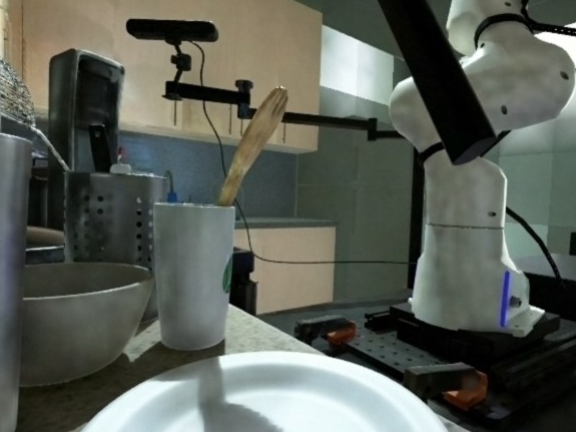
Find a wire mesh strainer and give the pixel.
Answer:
(35,130)

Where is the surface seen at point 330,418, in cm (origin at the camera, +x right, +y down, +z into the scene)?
(3.1, 14.7, 25.9)

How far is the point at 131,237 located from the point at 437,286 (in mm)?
411

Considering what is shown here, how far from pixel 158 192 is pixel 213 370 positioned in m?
0.249

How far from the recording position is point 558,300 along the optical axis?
0.696m

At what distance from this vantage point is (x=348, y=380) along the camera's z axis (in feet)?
0.942

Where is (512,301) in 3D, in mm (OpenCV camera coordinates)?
(317, 120, 491)

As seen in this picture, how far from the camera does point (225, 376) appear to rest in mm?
297

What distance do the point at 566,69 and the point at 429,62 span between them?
0.500 metres

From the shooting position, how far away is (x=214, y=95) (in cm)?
80.3

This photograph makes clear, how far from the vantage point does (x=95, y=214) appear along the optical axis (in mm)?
423

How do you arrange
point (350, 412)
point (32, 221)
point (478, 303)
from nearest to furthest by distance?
point (350, 412) → point (478, 303) → point (32, 221)

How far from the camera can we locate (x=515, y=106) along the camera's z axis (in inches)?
17.74

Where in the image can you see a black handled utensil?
(103, 146)

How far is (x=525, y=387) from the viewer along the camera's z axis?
41.0cm

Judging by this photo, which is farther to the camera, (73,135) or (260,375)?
(73,135)

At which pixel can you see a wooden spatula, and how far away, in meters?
(262, 116), 0.355 meters

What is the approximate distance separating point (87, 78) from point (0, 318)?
744 millimetres

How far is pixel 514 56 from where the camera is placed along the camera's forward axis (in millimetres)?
448

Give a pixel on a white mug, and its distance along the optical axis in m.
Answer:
(190, 248), 0.362 m

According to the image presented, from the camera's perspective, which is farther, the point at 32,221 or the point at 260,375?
the point at 32,221
